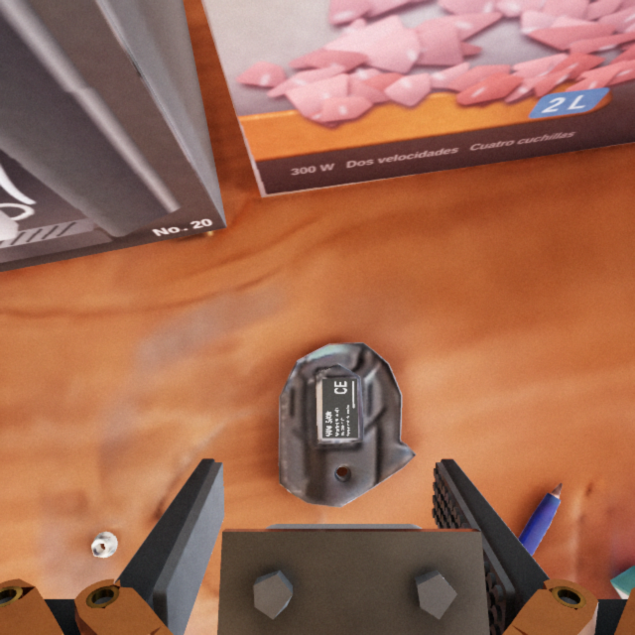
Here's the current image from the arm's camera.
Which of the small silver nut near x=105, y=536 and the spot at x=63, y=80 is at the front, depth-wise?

the spot at x=63, y=80

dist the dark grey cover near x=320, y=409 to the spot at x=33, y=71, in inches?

7.0 inches

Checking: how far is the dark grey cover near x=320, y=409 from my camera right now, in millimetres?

244 millimetres

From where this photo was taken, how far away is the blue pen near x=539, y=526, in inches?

9.8 inches

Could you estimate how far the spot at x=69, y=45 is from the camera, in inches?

5.1 inches

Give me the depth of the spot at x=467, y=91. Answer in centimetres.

21.0 centimetres

